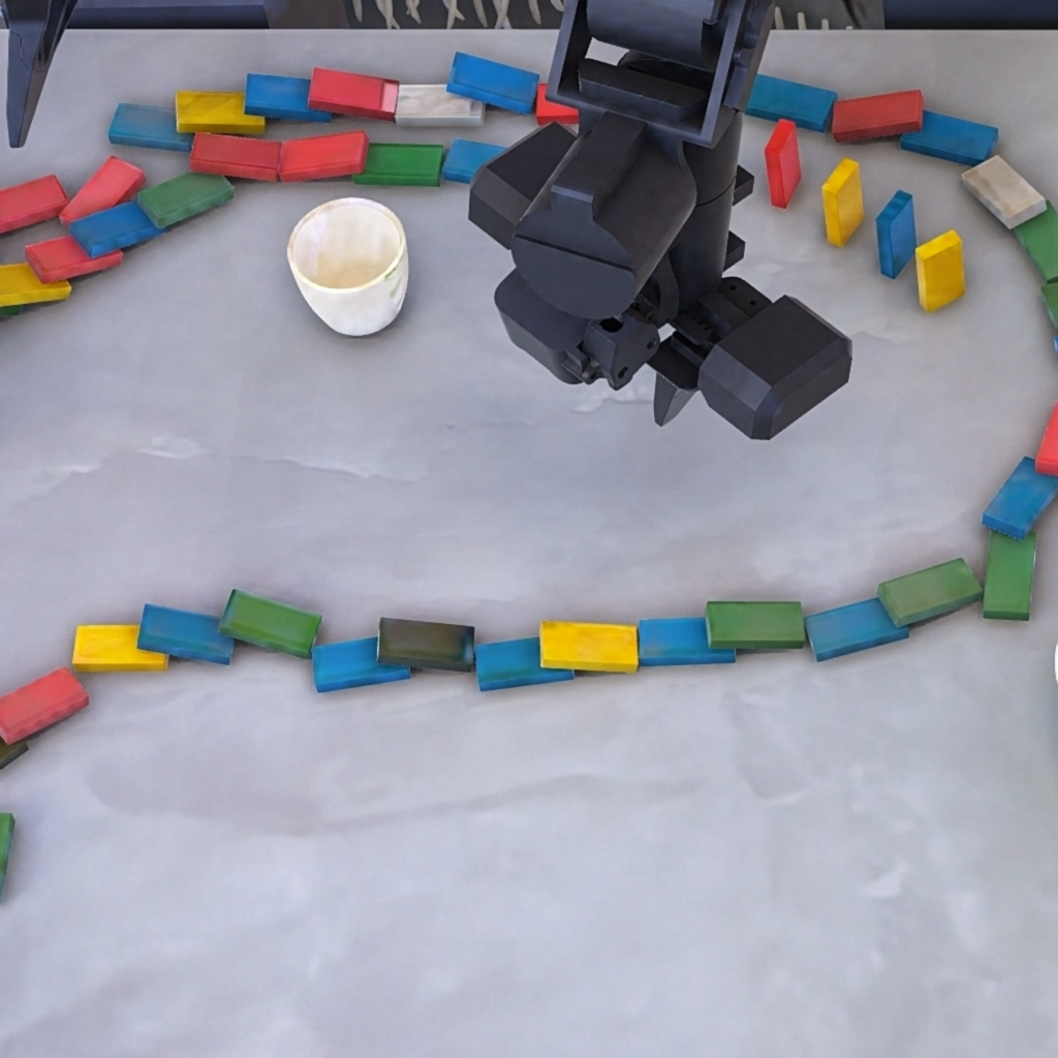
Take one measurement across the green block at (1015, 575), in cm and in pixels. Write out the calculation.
Actual size ~ 2.2 cm
Edge pixels: (985, 573), (1033, 577)
Size in the image = sqrt((1033 - 985)**2 + (577 - 573)**2) = 48 px
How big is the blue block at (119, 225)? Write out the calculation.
Actual size ~ 3.8 cm
Edge pixels: (76, 241), (147, 216)
Size in the image = sqrt((147 - 76)**2 + (241 - 216)**2) = 75 px
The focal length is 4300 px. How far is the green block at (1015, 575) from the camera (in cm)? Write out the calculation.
Depth = focal length * actual size / size in the image = 4300 * 2.2 / 48 = 197.1 cm
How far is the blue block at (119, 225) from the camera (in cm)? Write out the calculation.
Depth = focal length * actual size / size in the image = 4300 * 3.8 / 75 = 217.9 cm
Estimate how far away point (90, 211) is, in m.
2.149
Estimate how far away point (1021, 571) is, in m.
1.965
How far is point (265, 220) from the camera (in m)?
2.143
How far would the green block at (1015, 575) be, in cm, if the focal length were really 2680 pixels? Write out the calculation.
Depth = focal length * actual size / size in the image = 2680 * 2.2 / 48 = 122.8 cm
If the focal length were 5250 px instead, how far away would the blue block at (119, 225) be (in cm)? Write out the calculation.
Depth = focal length * actual size / size in the image = 5250 * 3.8 / 75 = 266.0 cm
